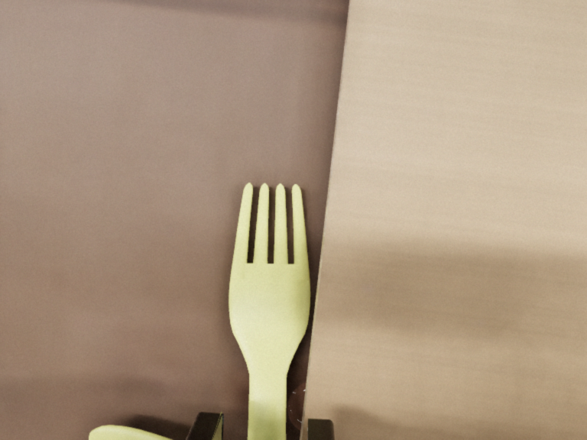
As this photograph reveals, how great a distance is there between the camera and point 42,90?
0.180 m

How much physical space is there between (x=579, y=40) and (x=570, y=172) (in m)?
0.040

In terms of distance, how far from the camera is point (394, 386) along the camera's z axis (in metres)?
0.173

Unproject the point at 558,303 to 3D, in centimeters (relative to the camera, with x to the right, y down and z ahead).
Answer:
(8.4, 2.7, 16.9)

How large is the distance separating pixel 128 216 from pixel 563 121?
0.145 metres

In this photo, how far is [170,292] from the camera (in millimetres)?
185

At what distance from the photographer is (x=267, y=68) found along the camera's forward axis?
0.178 meters

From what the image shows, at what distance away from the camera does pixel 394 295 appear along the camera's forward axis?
0.170 meters

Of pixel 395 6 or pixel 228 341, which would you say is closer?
pixel 395 6

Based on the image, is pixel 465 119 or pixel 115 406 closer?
pixel 465 119

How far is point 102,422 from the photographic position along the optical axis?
0.624ft

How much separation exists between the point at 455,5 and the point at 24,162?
151mm

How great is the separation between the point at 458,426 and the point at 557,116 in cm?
10.4

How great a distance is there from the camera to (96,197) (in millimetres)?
183

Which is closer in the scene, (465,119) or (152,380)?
(465,119)

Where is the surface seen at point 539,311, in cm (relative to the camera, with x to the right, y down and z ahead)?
(7.9, 2.9, 16.9)

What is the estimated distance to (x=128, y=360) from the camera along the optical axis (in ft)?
0.617
